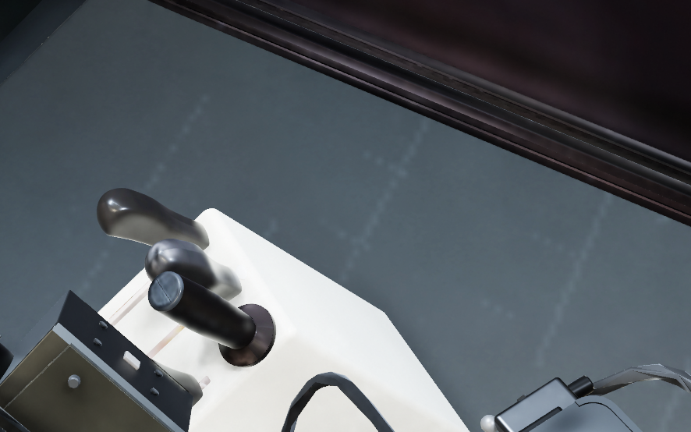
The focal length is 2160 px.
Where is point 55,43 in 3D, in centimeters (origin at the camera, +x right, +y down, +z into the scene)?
(-14.3, -8.5, 106.7)

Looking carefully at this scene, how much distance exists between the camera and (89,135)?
1.028 metres

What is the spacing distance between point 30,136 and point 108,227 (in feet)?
0.876

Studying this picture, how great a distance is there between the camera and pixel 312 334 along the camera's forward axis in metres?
0.788

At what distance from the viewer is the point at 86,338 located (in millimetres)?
559

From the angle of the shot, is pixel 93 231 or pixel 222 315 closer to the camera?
pixel 222 315

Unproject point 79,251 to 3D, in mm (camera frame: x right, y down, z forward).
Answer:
(-121, 16, 980)

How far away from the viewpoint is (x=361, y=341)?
844 millimetres

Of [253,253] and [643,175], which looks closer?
[253,253]

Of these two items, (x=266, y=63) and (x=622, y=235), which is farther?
(x=266, y=63)

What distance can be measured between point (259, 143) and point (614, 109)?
0.167m

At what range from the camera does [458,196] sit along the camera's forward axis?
0.998 metres

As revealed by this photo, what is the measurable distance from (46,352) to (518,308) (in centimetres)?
43.0

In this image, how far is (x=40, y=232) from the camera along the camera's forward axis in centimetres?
98.8

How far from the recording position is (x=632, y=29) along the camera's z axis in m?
0.955

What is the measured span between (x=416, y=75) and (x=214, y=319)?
11.91 inches

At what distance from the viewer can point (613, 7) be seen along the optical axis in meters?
0.952
